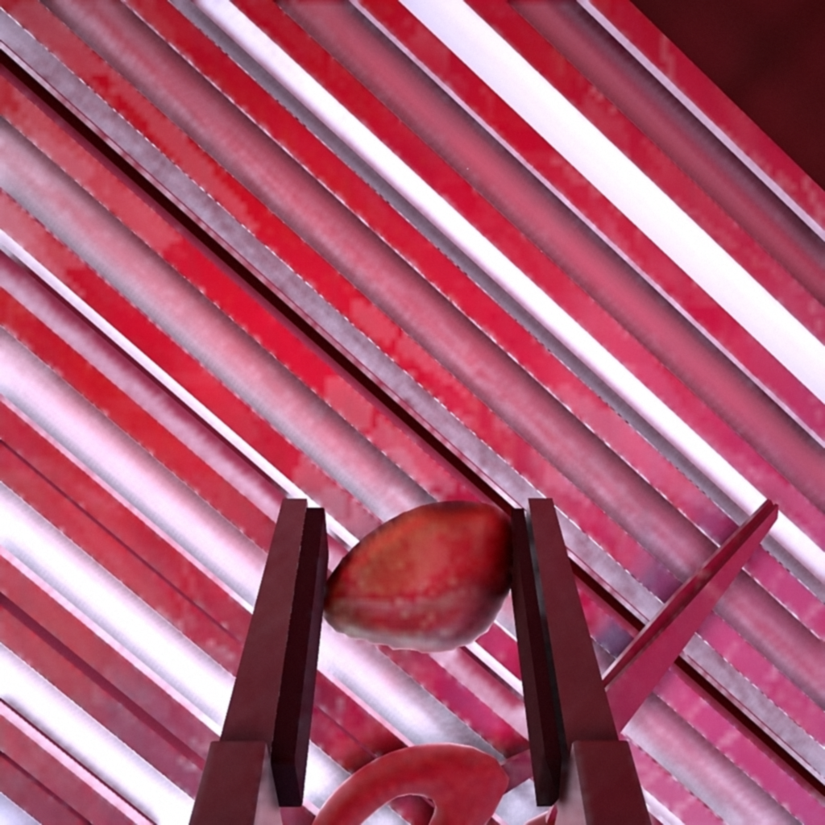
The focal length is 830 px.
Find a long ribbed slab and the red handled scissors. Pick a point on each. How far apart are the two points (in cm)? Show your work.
Long ribbed slab: at (240, 156), depth ≈ 19.1 cm
Red handled scissors: at (415, 770), depth ≈ 17.6 cm
Offset across the image ≈ 14.1 cm
Depth offset = 19.1 - 17.6 = 1.5 cm
Total distance = √(offset across the image² + depth offset²) = √(14.1² + 1.5²) = 14.2 cm
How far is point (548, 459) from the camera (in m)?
0.20
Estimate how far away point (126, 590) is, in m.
0.19
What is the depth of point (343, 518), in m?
0.18
